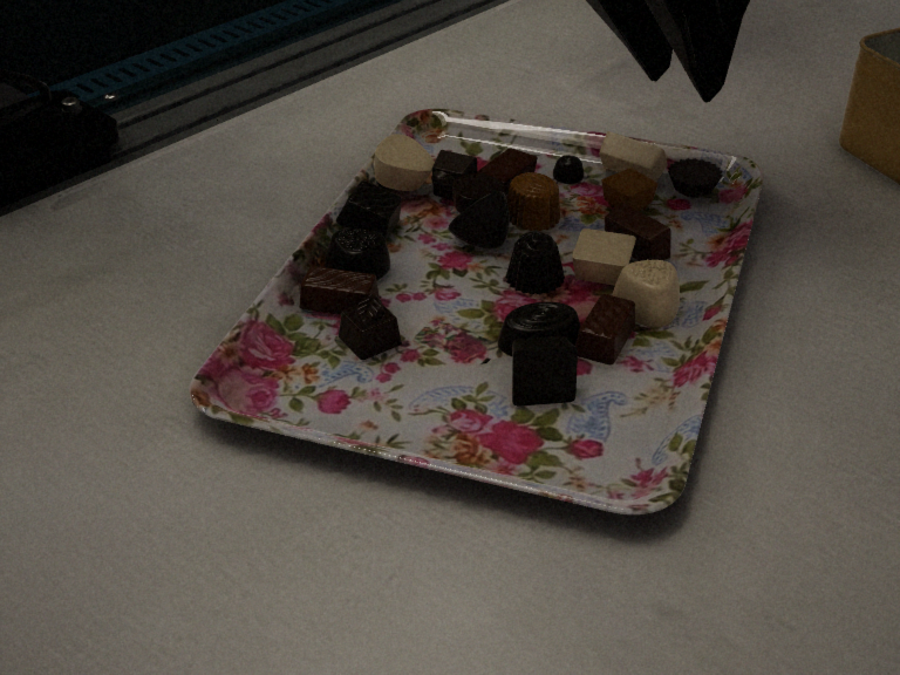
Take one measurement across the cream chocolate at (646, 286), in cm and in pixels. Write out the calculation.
Real size ≈ 3.1 cm
Edges: (646, 260), (646, 325)
Size in the image = 325 − 260 = 65 px
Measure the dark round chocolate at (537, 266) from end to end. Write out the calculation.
Real size ≈ 3.0 cm
Edges: (530, 294), (547, 234)
Size in the image = √((547 − 530)² + (294 − 234)²) = 62 px
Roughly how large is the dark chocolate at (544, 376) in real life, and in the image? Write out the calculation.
Real size ≈ 2.9 cm
Edges: (544, 337), (544, 404)
Size in the image = 404 − 337 = 67 px
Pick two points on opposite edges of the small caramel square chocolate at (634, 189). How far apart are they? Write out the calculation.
Real size ≈ 2.8 cm
Edges: (602, 185), (654, 192)
Size in the image = √((654 − 602)² + (192 − 185)²) = 52 px
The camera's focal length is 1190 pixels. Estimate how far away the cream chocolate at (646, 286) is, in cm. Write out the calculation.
Distance from the camera = focal length × real size / size in the image = 1190 × 3.1 / 65 = 56.8 cm
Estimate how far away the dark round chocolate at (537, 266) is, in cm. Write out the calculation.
Distance from the camera = focal length × real size / size in the image = 1190 × 3.0 / 62 = 57.6 cm
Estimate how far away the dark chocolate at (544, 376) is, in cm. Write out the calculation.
Distance from the camera = focal length × real size / size in the image = 1190 × 2.9 / 67 = 51.5 cm
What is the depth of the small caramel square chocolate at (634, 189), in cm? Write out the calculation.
Distance from the camera = focal length × real size / size in the image = 1190 × 2.8 / 52 = 64.1 cm
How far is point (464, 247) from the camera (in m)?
0.61
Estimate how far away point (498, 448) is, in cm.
48.9
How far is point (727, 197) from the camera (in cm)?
64.9
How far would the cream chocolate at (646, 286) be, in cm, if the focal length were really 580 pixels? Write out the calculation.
Distance from the camera = focal length × real size / size in the image = 580 × 3.1 / 65 = 27.7 cm
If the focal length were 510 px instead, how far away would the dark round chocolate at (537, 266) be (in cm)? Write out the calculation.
Distance from the camera = focal length × real size / size in the image = 510 × 3.0 / 62 = 24.7 cm
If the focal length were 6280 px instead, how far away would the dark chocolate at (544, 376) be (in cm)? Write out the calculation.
Distance from the camera = focal length × real size / size in the image = 6280 × 2.9 / 67 = 271.8 cm
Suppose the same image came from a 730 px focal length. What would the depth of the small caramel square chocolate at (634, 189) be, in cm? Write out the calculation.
Distance from the camera = focal length × real size / size in the image = 730 × 2.8 / 52 = 39.3 cm
